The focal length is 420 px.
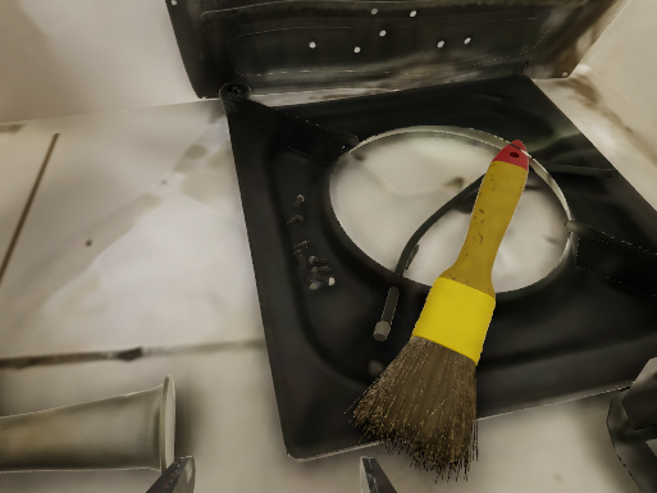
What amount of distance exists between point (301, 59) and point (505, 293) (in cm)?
19.0

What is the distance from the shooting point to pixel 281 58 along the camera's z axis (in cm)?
26.8

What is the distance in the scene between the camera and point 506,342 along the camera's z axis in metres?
0.184

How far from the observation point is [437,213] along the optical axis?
225mm

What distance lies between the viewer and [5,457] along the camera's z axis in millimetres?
128

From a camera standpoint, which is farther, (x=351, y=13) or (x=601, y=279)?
(x=351, y=13)

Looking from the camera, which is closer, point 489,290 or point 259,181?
point 489,290

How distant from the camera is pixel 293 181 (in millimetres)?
243

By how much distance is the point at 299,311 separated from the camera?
0.184 m

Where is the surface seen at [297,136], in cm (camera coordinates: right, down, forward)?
(-1.9, -6.5, 25.1)

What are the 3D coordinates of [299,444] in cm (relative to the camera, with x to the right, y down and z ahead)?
(-1.1, 7.2, 14.8)

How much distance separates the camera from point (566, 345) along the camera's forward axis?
0.185 m

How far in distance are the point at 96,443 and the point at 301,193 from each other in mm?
154

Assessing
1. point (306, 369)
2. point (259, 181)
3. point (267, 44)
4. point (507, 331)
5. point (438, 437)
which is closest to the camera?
point (438, 437)

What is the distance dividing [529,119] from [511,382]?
18.4cm

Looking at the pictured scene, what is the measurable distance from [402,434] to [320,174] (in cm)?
15.1

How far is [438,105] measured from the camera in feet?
0.939
